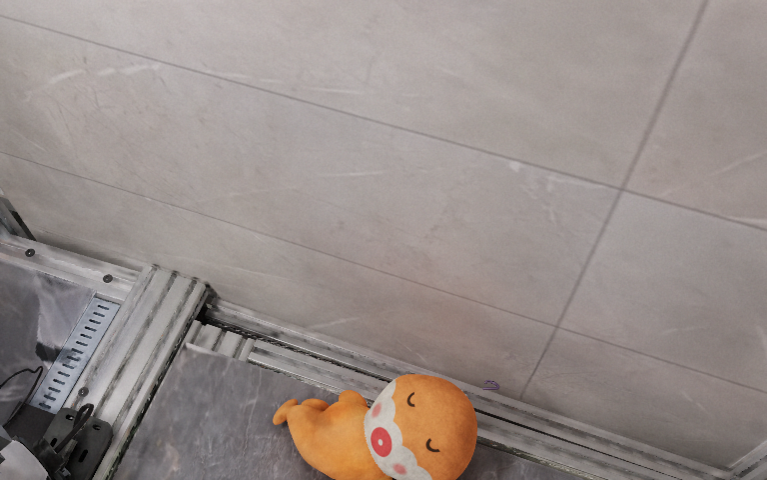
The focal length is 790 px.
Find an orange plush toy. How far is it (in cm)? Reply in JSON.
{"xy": [353, 439], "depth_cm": 88.1}
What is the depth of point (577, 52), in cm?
52.5
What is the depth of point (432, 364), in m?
1.03
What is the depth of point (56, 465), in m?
0.80
